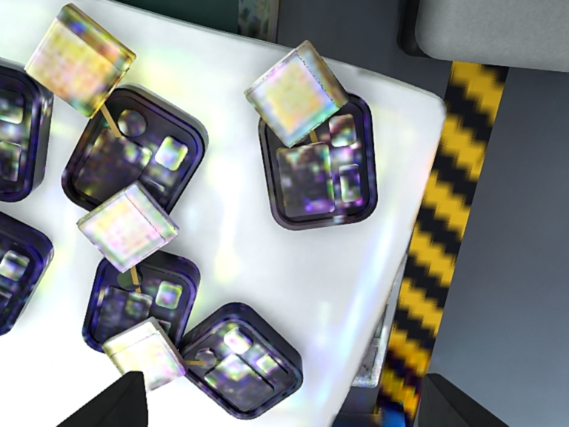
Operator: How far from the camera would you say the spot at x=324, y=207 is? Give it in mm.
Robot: 195
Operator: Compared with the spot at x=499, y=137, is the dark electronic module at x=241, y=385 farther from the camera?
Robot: no
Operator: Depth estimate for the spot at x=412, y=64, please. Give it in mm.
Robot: 912
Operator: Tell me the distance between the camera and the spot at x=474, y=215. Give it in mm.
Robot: 1027
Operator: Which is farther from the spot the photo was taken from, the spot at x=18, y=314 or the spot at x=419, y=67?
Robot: spot at x=419, y=67
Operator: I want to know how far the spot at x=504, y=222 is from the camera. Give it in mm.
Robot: 1034
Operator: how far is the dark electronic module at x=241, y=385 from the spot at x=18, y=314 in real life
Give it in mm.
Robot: 96
